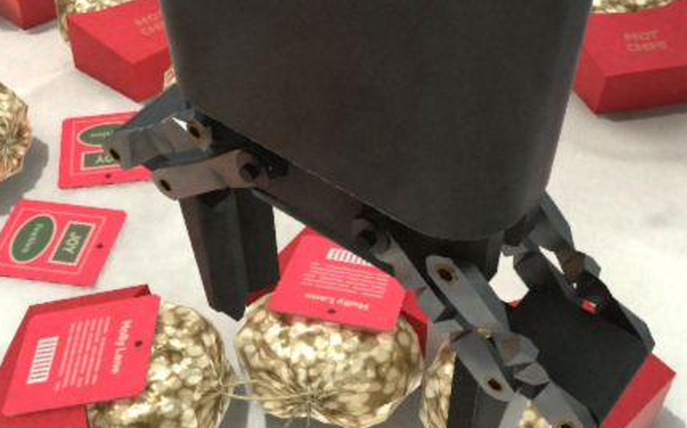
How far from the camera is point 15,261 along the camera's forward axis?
472 mm

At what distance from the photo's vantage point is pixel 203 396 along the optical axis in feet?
1.24

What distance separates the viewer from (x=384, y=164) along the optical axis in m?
0.20

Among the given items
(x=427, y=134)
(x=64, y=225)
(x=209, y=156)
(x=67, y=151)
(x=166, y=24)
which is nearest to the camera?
(x=427, y=134)

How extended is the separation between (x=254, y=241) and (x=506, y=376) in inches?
4.22

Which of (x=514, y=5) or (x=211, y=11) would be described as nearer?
(x=514, y=5)

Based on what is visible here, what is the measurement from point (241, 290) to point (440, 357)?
10.2 centimetres

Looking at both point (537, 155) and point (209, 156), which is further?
point (209, 156)

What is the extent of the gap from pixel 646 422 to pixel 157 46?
0.32 metres

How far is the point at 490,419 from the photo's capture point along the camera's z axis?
26.1 cm

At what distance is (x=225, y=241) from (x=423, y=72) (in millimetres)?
130

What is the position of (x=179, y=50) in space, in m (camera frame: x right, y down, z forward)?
(-0.036, -0.036, 0.226)

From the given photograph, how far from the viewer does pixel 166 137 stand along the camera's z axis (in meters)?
0.27

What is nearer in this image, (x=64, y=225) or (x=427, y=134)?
(x=427, y=134)

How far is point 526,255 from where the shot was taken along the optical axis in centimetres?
25.0

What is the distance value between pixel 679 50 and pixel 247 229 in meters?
0.32

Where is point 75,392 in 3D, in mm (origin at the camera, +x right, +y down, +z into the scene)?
(-99, 66, 372)

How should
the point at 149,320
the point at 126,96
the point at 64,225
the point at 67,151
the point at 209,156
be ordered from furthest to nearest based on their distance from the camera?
the point at 126,96 → the point at 67,151 → the point at 64,225 → the point at 149,320 → the point at 209,156

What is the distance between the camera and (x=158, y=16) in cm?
55.9

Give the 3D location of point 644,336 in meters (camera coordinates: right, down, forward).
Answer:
(0.072, 0.029, 0.242)

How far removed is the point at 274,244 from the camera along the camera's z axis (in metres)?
0.32

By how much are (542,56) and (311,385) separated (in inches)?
8.94

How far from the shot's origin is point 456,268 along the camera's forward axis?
0.22 m
